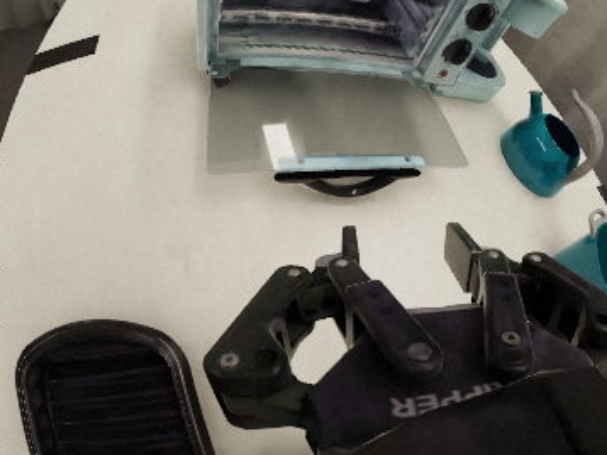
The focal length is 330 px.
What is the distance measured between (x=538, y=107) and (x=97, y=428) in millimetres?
603

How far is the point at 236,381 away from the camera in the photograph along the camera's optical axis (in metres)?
0.076

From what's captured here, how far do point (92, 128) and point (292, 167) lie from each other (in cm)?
23.1

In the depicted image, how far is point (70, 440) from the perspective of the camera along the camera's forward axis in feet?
0.567

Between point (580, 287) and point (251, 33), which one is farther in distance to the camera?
point (251, 33)

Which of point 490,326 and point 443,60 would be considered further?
point 443,60

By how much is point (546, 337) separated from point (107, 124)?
384 millimetres

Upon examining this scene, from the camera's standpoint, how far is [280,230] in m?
0.280

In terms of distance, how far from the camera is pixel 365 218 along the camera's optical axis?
0.299 m

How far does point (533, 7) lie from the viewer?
0.822 feet

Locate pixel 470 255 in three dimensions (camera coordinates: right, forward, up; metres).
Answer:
(0.071, 0.126, -0.012)

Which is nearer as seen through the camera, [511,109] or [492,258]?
[492,258]

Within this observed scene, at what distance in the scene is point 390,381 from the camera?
7.1 cm

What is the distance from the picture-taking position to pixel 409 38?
1.170 ft

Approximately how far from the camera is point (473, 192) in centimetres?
33.8

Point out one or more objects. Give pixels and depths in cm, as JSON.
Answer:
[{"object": "light blue toaster oven", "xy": [387, 19], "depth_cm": 40.1}, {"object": "black tray", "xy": [100, 411], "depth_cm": 19.0}, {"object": "teal kettle", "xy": [550, 170], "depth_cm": 32.4}]

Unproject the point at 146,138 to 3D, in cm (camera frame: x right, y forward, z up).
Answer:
(-16.0, 29.4, 8.7)

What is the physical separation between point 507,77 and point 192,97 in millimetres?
550
